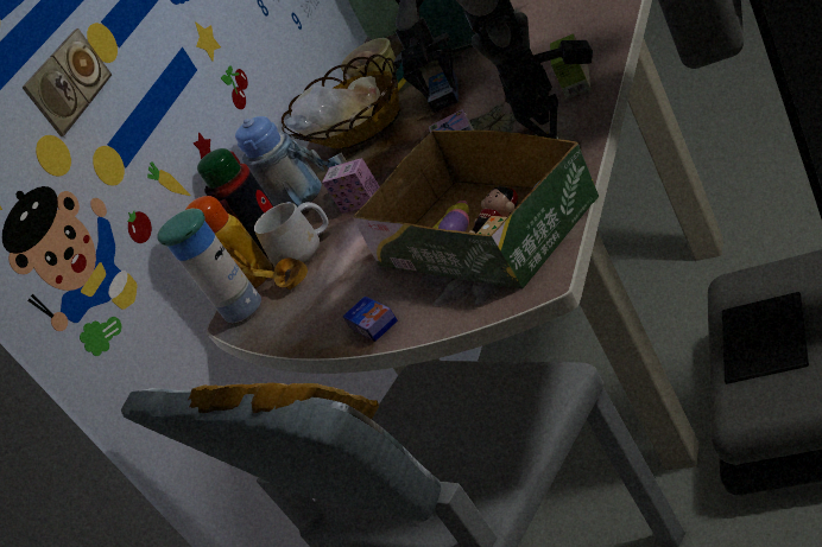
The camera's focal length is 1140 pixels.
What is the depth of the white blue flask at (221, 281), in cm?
187.3
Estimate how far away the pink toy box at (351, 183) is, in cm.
197.6
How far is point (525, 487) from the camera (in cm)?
172.0
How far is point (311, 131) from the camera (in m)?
2.08
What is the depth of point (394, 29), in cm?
244.8
